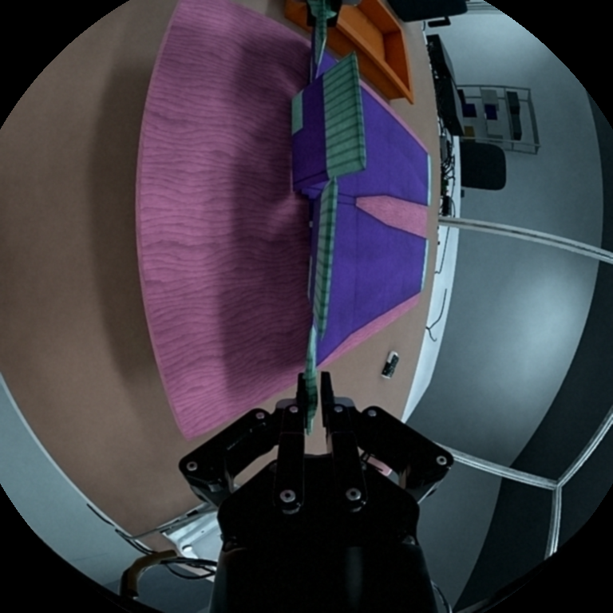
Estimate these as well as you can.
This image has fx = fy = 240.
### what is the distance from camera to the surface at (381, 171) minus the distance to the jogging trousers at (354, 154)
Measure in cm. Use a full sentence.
In this image, the surface at (381, 171) is behind the jogging trousers at (354, 154) by roughly 15.9 cm.

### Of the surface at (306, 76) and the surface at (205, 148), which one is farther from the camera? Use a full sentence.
Checking the surface at (205, 148) against the surface at (306, 76), the farther from the camera turns out to be the surface at (306, 76).

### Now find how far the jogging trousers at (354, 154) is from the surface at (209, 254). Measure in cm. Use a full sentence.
The Euclidean distance from the surface at (209, 254) to the jogging trousers at (354, 154) measures 10.6 cm.

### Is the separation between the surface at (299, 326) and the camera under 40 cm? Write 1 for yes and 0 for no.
1

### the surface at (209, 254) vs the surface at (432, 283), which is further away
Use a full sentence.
When the surface at (209, 254) and the surface at (432, 283) are compared by camera distance, the farther is the surface at (432, 283).

